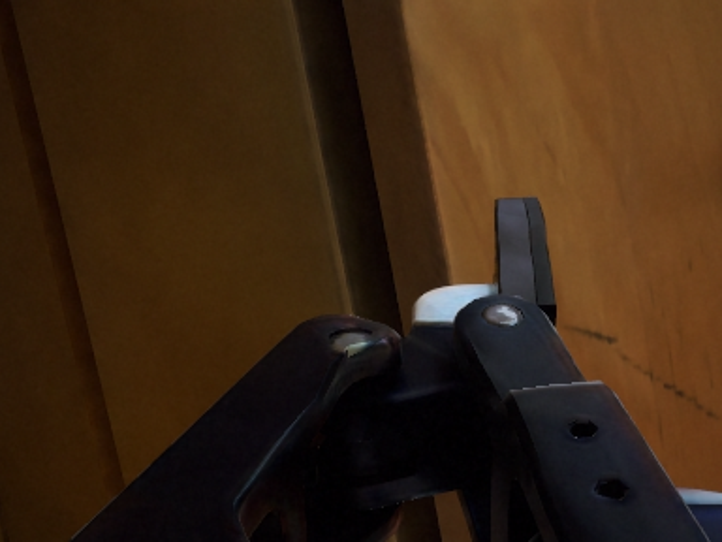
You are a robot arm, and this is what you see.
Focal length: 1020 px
Question: Is the surface at 155,379 in front of the surface at 623,411, as seen from the camera?
Answer: no

Question: Give the 3D distance separating the surface at 589,497 and the surface at 339,328.
Answer: approximately 1.7 in

Question: checking depth order, the surface at 339,328 or the surface at 589,497 nearer the camera?
Answer: the surface at 589,497

Question: Which is the more distant of the surface at 288,170 and the surface at 587,526?
Answer: the surface at 288,170

Question: Tell me the distance from the camera to the surface at 194,4.
Answer: approximately 12.0 in

Question: What's the 3D distance the surface at 623,411 to the surface at 155,379?
Answer: approximately 12.5 in

